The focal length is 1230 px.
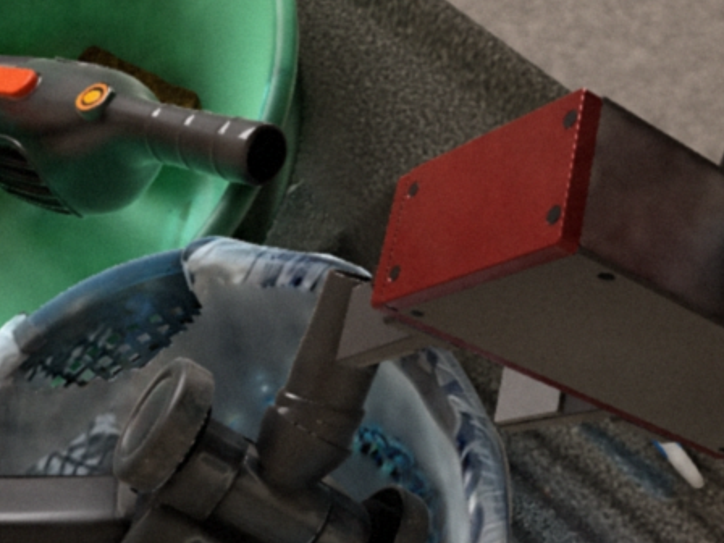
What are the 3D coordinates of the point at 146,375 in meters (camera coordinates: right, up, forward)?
(-0.108, -0.052, 0.624)

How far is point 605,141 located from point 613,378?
92 millimetres

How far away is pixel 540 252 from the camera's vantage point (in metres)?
0.294

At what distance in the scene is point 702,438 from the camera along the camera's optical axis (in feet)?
1.315

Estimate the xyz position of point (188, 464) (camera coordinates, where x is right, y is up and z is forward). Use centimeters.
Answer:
(-7.0, -7.8, 50.4)

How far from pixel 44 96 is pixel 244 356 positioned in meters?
0.237

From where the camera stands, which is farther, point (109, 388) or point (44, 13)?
point (44, 13)

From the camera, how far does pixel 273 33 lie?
2.452 ft

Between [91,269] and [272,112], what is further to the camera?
[91,269]

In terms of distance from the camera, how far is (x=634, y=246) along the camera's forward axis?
0.984 ft

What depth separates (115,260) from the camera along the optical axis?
0.913 metres

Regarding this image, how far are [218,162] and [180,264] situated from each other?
11.4 centimetres

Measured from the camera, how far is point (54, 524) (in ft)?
1.685

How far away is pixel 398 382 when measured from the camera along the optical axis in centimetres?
58.2

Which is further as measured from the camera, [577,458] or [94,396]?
[577,458]

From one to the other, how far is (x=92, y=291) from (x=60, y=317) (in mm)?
20

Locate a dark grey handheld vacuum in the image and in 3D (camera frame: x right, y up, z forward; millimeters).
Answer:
(67, 128), at (-175, 85, 744)

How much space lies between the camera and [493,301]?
32.9cm
